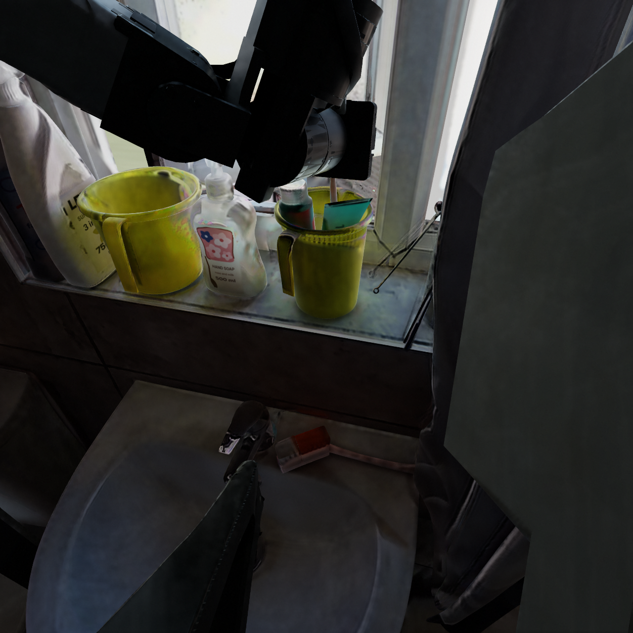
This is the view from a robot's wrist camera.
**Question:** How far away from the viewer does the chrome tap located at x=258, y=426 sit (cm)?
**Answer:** 53.7 cm

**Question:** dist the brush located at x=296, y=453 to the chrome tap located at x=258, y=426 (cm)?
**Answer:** 6.2 cm

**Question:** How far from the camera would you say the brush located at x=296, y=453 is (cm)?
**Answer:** 53.7 cm

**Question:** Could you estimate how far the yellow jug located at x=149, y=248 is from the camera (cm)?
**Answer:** 49.2 cm

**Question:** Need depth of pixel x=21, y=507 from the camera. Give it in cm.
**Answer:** 76.8 cm

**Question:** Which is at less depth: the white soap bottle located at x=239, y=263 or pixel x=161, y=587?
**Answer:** pixel x=161, y=587

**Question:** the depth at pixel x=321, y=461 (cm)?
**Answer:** 56.7 cm

